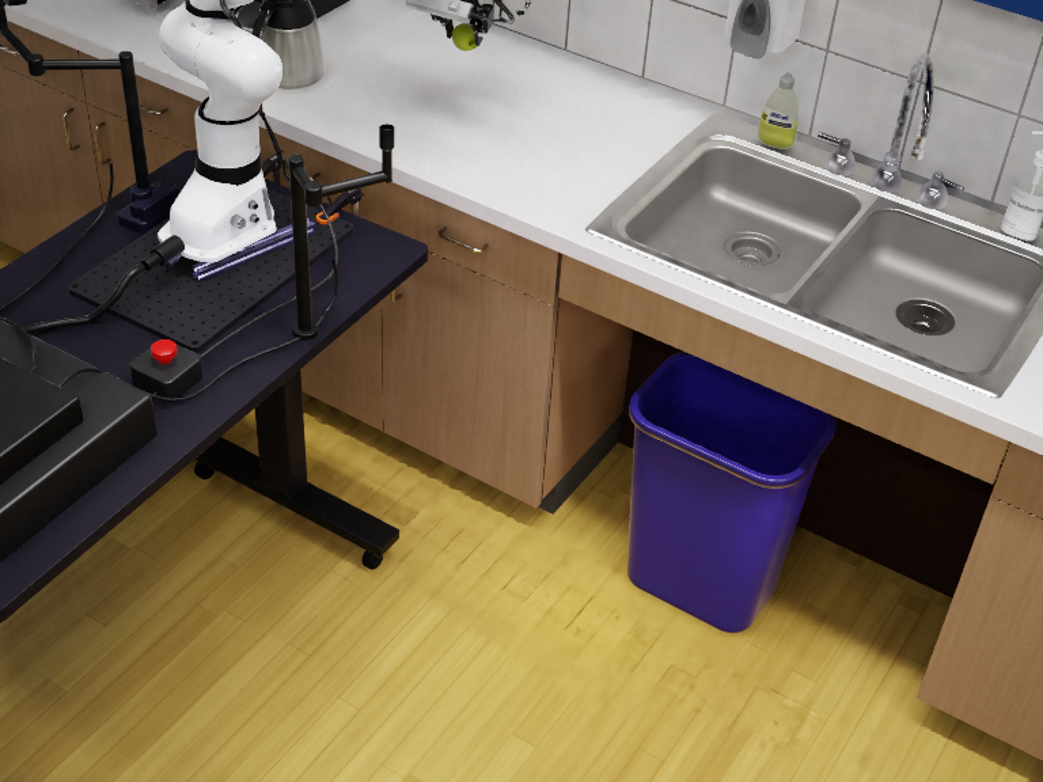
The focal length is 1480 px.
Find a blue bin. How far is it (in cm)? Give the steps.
Position in the image: (731, 550)
Edge pixels: (632, 464), (795, 527)
Span in pixels = sqrt((795 - 632)^2 + (527 - 464)^2) = 175 px
Actual span ≈ 36.6 cm
Depth = focal length * actual span / span in pixels = 1480 * 36.6 / 175 = 309.5 cm
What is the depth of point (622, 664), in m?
3.14
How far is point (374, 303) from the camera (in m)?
2.69
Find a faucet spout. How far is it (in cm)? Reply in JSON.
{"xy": [928, 91], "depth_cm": 267.5}
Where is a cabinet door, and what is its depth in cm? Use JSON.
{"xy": [480, 413], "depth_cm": 328.7}
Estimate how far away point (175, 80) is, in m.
3.20
